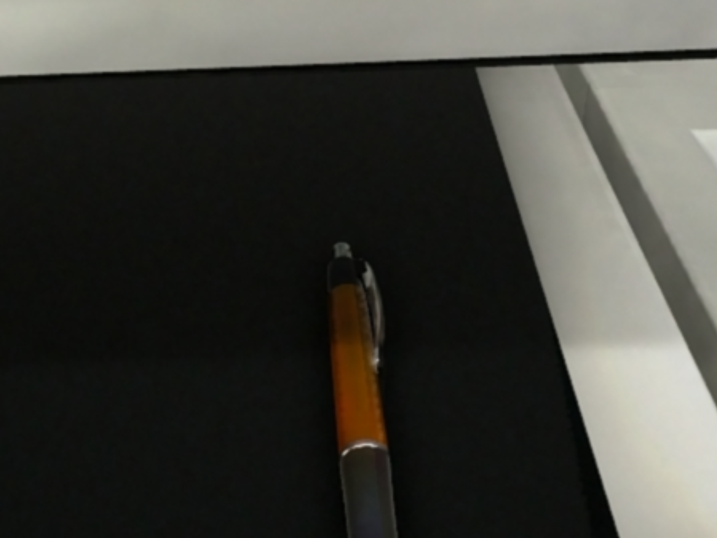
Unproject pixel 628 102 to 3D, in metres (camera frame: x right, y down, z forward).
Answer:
(0.123, -0.076, 0.405)

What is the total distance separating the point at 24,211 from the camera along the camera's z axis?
0.324m

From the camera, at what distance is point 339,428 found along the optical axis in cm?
23.0

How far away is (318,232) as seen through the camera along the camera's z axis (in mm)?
309

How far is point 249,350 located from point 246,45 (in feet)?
0.561

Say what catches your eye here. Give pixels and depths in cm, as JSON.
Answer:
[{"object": "writing instrument", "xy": [372, 446], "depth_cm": 22.1}]

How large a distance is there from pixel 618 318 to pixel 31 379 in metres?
0.175

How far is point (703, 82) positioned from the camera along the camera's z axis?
0.419 meters

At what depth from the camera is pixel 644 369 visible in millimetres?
256

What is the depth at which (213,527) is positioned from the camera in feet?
0.715

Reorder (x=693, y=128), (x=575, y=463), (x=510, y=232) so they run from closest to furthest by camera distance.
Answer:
1. (x=575, y=463)
2. (x=510, y=232)
3. (x=693, y=128)

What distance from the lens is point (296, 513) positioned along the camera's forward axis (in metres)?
0.221

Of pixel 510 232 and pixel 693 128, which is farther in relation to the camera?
pixel 693 128

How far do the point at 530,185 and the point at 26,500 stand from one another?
7.91 inches

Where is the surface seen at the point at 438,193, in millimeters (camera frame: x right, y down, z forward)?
(29, -28, 326)

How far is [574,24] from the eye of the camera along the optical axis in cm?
10.3

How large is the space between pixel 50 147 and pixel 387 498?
0.224 meters
